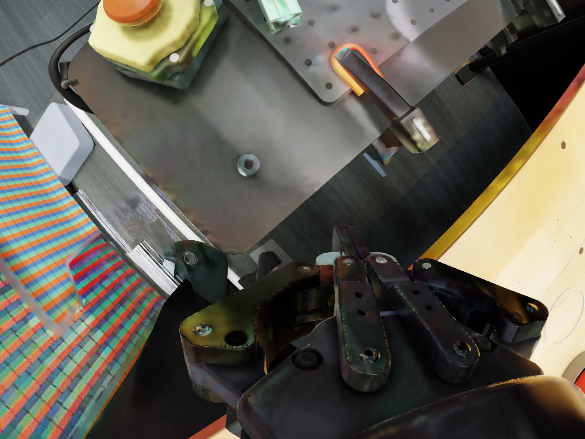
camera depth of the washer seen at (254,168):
263 mm
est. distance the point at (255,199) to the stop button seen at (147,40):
150 mm
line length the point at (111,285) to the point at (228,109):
776 mm
